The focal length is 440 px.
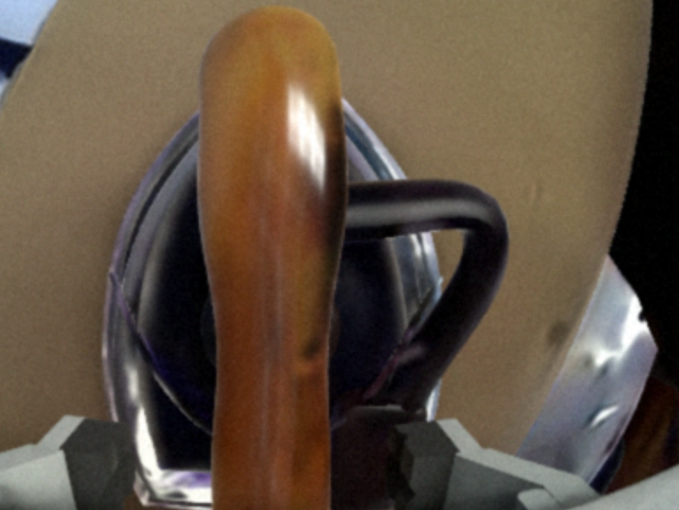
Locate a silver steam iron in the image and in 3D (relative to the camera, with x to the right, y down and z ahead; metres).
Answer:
[294,238], at (-0.008, -0.003, 0.080)

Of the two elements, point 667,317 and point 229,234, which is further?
point 667,317

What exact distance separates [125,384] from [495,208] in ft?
0.491

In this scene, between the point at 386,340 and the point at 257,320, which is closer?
the point at 257,320

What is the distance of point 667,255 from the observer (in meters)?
0.286

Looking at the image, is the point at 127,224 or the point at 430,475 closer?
the point at 430,475

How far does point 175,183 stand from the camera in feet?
0.508

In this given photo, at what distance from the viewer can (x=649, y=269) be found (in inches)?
11.20

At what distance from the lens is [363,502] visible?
13.1cm

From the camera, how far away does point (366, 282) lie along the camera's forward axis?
13.8cm

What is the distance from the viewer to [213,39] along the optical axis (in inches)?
3.51

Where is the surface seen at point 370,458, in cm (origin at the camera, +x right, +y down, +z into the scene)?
(1.1, 6.5, 13.0)

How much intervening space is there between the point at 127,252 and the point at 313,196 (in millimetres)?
125

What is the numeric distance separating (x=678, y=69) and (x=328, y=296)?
0.411 metres

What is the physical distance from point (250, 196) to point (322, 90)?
2.6 cm

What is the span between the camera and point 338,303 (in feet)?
0.438

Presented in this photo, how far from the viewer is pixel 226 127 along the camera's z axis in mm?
81

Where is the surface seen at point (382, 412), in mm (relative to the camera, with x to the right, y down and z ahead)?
(14, 49, 129)
